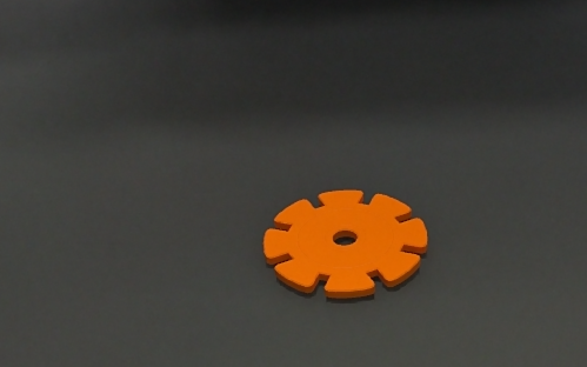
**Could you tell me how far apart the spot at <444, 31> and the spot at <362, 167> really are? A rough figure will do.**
7 cm.

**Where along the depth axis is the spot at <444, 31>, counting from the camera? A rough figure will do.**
29 cm.

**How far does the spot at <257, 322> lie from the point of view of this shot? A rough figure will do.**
20 cm.

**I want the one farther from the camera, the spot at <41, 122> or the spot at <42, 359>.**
The spot at <41, 122>.

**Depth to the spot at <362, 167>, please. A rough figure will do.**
24 cm.

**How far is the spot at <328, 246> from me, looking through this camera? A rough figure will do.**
21 cm.

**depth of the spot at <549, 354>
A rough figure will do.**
19 cm.

